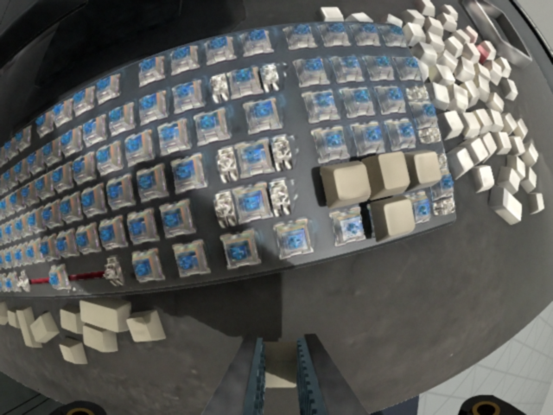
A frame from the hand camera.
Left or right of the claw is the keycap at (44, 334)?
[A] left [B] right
A
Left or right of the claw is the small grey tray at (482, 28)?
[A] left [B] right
B
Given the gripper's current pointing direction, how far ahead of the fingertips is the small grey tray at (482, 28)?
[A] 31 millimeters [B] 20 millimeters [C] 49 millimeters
A
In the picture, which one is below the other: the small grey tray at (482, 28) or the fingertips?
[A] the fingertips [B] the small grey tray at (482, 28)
A
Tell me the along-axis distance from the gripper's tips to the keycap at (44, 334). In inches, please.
1.0 inches
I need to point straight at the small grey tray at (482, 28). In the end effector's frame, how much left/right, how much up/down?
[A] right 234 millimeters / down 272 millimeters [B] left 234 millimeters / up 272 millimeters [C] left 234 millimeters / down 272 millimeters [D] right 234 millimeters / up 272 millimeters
D
